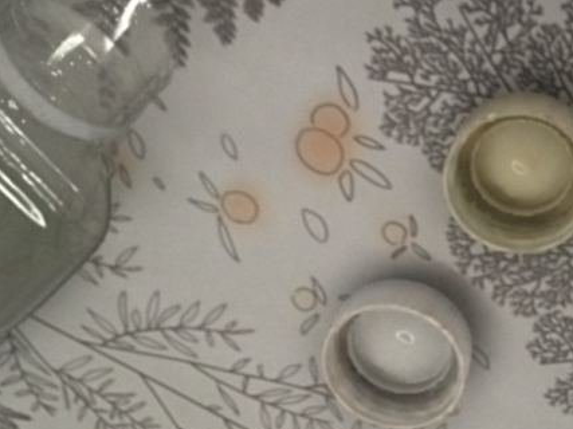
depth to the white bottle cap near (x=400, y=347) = 24.0 cm
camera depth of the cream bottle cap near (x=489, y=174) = 21.6 cm
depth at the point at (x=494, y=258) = 22.5 cm
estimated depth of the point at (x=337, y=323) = 22.8 cm
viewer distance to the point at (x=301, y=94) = 22.3 cm
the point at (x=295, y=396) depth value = 25.6 cm
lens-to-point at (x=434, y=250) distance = 22.8 cm
